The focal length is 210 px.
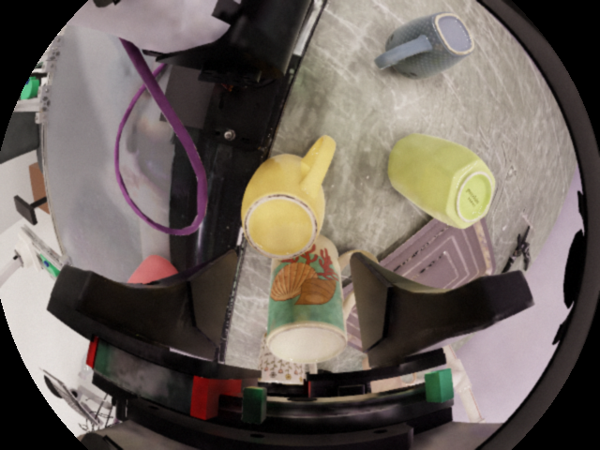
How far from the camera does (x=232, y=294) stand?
332 mm

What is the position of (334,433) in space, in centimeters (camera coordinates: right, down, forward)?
(0.6, 3.5, 2.3)

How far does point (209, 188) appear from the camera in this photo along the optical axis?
0.25m

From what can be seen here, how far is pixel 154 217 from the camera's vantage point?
268mm

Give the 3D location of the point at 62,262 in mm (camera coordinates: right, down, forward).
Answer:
(-641, 100, 305)

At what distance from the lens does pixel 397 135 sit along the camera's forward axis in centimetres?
21.9

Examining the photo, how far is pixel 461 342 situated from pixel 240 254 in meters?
0.69

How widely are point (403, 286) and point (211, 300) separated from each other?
9.8 centimetres

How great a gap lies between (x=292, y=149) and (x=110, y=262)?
440mm

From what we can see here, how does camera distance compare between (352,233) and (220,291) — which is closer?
(220,291)

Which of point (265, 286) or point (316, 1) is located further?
point (265, 286)

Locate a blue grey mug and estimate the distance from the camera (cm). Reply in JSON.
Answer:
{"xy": [426, 44], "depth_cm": 11.1}

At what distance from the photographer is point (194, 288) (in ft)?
0.29

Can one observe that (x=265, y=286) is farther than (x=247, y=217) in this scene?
Yes

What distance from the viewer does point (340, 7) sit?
14.7 cm

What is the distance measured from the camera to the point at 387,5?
0.14m

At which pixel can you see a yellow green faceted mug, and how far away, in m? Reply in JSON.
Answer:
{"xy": [448, 178], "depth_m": 0.135}

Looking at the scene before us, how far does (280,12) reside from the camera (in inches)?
2.48

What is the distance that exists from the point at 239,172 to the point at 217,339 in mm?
187
